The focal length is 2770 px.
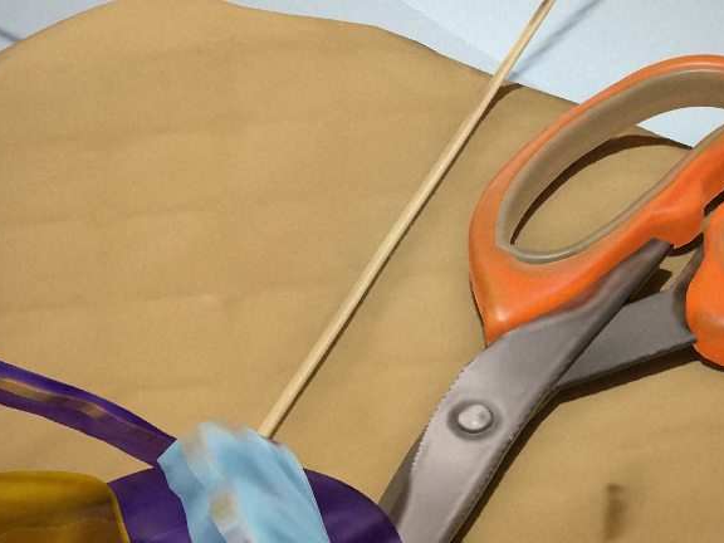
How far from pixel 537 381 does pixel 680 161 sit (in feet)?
0.234

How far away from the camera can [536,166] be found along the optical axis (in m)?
0.636

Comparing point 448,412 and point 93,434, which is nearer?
point 93,434

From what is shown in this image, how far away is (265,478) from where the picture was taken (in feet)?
1.133

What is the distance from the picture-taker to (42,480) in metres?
0.456

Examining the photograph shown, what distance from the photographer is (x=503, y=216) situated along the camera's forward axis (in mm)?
624

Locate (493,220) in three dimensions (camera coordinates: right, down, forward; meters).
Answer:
(0.030, -0.011, 0.623)

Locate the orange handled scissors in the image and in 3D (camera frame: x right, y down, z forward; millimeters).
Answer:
[527, 313], at (36, 9, 606)

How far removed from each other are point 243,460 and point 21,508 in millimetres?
118

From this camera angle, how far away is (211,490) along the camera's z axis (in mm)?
336

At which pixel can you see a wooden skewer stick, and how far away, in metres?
[412, 205], 0.642 metres

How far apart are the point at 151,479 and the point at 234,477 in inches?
4.76

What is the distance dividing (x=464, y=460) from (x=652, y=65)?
0.125 meters

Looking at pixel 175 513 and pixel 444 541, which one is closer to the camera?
pixel 175 513

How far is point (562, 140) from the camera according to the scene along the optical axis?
64.1 cm

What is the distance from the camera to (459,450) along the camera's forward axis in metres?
0.582

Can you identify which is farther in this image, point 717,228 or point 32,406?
point 717,228

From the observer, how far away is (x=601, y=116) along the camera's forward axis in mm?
647

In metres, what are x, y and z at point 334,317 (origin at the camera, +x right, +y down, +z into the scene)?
(-0.006, 0.010, 0.617)
